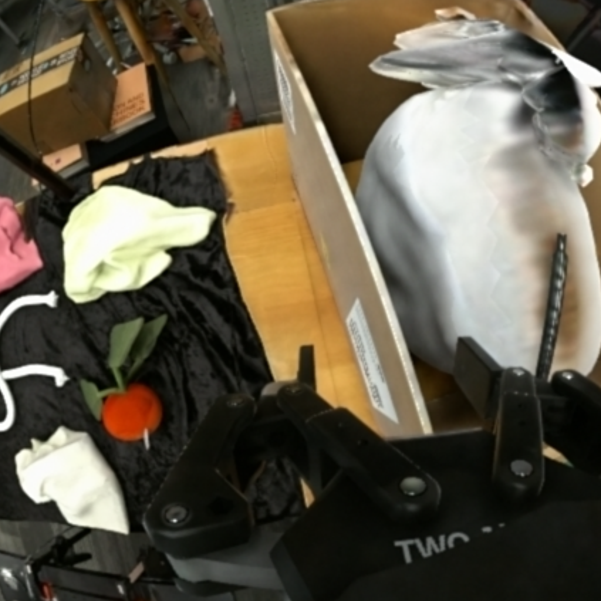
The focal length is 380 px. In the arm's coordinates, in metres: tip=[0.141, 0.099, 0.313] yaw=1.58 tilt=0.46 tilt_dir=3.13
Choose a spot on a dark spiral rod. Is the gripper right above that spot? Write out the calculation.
Dark spiral rod: at (559, 286)
Where the gripper would land: (341, 362)
Gap right in the picture ≈ 0.111 m
Gap up in the picture ≈ 0.033 m
Picture right, in the arm's axes = (cos(yaw), sin(yaw)) = (cos(1.58), sin(1.58)) = (-0.009, 1.000)
Picture up, in the arm's axes = (-sin(yaw), cos(yaw)) = (-1.000, -0.009)
Move = gap right * picture right + gap up * picture up = 0.111 * (-0.009, 1.000) + 0.033 * (-1.000, -0.009) = (-0.034, 0.111) m
Goal = tip + move = (0.141, 0.099) + (-0.034, 0.111) = (0.107, 0.210) m
Length of the move = sqrt((-0.034)^2 + 0.111^2) = 0.116 m
Lined up (within 0.02 m)? 0.116 >= 0.02, so no
